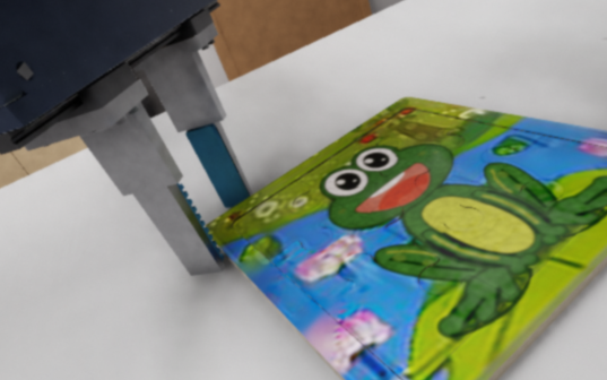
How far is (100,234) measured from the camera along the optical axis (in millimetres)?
265

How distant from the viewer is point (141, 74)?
0.66 meters

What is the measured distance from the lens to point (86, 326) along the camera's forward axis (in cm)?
19.5

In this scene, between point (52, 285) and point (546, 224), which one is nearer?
point (546, 224)

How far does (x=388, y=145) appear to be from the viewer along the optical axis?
229 millimetres

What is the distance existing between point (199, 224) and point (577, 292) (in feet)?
0.45

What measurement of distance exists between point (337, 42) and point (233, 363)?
0.37 metres

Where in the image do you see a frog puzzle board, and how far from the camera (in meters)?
(603,238), 0.138 meters

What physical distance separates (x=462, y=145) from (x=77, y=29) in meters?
0.17

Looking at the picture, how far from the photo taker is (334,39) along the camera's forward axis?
0.46m

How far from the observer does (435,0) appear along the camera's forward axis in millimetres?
454

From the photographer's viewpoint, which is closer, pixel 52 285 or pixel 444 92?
pixel 52 285

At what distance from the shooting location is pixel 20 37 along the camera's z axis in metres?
0.10

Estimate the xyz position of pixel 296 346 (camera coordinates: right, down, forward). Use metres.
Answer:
(-0.002, 0.054, 0.149)

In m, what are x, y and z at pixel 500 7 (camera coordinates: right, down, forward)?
(0.167, -0.155, 0.369)

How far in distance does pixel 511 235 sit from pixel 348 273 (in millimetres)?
58

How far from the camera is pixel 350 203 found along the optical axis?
19.8cm
